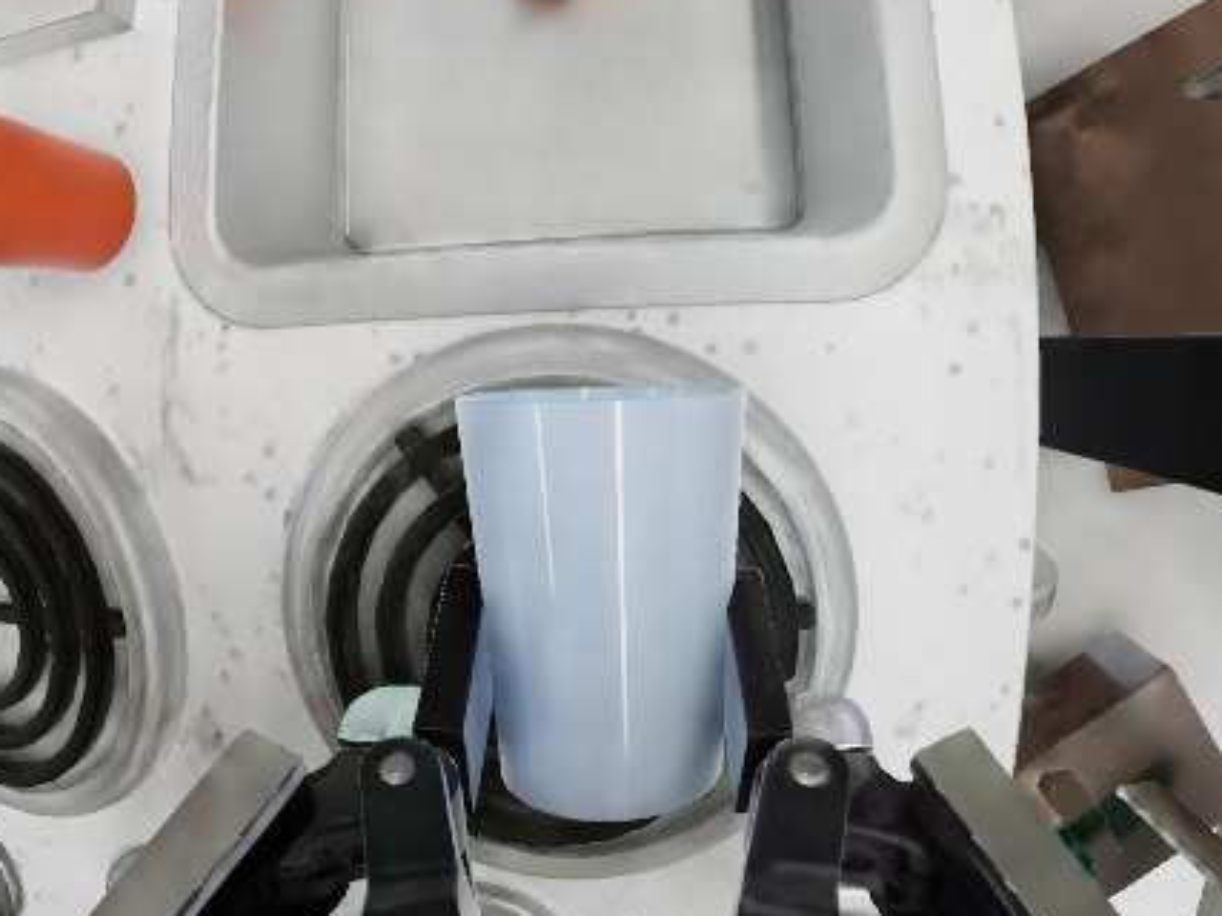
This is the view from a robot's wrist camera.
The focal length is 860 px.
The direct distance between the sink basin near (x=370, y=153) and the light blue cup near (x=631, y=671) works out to nineteen centimetres.
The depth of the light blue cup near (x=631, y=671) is twelve centimetres.
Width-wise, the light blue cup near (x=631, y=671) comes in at four centimetres.
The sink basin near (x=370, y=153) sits twenty-five centimetres from the camera.
